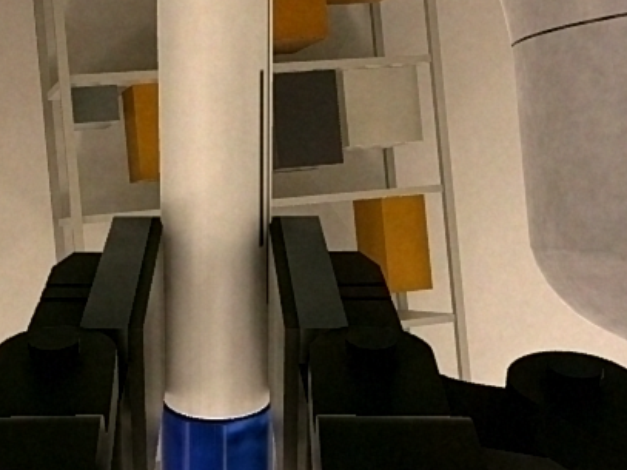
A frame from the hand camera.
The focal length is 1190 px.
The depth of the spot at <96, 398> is 11 centimeters.
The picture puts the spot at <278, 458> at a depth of 14 centimeters.
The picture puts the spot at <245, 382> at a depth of 15 centimeters.
